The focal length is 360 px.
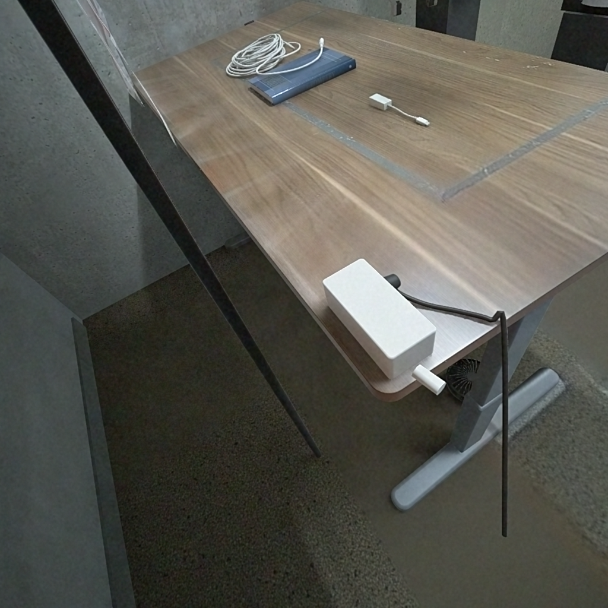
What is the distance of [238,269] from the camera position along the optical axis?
1823 mm

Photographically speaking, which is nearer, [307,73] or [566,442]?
[307,73]

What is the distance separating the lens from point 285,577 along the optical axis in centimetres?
102.0

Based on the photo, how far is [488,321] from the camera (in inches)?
16.38

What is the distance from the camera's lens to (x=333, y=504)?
43.47 inches

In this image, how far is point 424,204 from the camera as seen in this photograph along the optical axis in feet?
1.853

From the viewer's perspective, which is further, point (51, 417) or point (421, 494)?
point (51, 417)

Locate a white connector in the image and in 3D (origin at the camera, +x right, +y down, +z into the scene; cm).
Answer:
[380, 103], at (16.0, -42.1, 76.0)

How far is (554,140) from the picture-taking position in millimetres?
593

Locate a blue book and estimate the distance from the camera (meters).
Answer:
(278, 88), 0.893 meters

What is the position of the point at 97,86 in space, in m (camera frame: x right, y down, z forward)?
(-0.177, -0.186, 0.311)

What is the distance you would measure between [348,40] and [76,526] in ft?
5.228

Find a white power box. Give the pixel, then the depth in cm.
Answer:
(348, 290), 42.8 cm

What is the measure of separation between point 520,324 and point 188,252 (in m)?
0.502

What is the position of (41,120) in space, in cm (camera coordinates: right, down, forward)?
(-90.9, -63.7, 125.9)

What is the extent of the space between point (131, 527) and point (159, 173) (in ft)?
4.419

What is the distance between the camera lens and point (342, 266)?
20.55 inches

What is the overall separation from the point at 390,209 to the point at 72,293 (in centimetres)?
168.5

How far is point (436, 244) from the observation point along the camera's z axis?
0.510 m

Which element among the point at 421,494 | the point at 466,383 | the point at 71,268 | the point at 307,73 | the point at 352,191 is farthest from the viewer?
the point at 71,268
